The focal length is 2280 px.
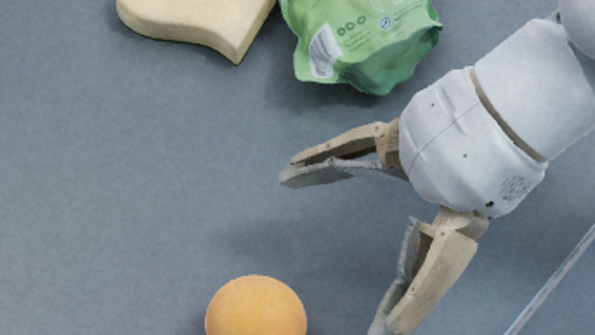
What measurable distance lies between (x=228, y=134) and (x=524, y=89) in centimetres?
30.2

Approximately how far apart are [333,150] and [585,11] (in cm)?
22.3

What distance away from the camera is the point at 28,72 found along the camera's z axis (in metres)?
1.725

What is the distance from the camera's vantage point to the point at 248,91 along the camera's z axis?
1708 millimetres

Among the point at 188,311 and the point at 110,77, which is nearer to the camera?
the point at 188,311

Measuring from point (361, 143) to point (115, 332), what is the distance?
0.737ft

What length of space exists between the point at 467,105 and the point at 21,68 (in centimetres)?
40.8

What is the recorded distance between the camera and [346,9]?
1671 millimetres

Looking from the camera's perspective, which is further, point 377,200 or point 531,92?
point 377,200

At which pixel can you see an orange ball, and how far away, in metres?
(250, 316), 1.540 metres

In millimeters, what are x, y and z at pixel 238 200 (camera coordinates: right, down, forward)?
(-43, 24, 1660)

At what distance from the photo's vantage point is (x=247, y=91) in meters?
1.708

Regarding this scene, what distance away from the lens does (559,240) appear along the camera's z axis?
64.24 inches

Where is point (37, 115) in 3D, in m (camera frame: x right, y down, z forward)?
(-0.195, -0.039, 1.705)

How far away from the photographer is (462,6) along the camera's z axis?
1738 millimetres

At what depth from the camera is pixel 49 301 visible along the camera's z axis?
162.5cm

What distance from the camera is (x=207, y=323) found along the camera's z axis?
156.2cm

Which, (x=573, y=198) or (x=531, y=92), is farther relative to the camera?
(x=573, y=198)
